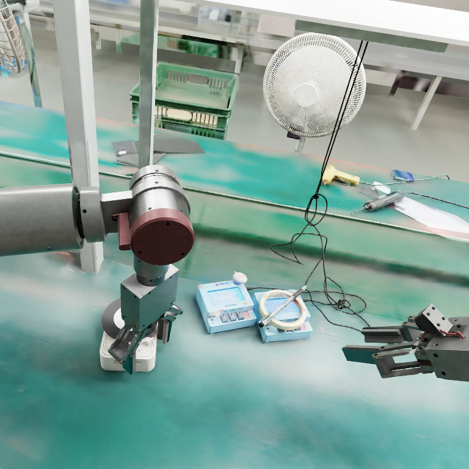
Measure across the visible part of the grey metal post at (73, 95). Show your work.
True size ~ 5.1 cm
Edge pixels: (62, 97), (93, 94)
Size in pixels = sqrt((93 - 62)**2 + (97 - 94)**2) = 31 px
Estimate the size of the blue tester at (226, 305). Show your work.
True size ~ 10.9 cm
Edge pixels: (200, 310), (252, 301)
Size in pixels = sqrt((252 - 200)**2 + (310 - 301)**2) = 53 px
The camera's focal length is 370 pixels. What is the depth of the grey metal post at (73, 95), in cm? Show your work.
Depth = focal length * true size / size in pixels = 370 * 5.1 / 31 = 60.9 cm
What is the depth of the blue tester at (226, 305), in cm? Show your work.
Depth = focal length * true size / size in pixels = 370 * 10.9 / 53 = 76.1 cm
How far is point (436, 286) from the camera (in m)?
0.972
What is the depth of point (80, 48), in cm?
55.9
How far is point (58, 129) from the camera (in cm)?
140.9
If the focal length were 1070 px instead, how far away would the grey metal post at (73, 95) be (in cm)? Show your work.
Depth = focal length * true size / size in pixels = 1070 * 5.1 / 31 = 176.0 cm
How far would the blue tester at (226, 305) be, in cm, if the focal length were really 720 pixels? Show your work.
Depth = focal length * true size / size in pixels = 720 * 10.9 / 53 = 148.1 cm
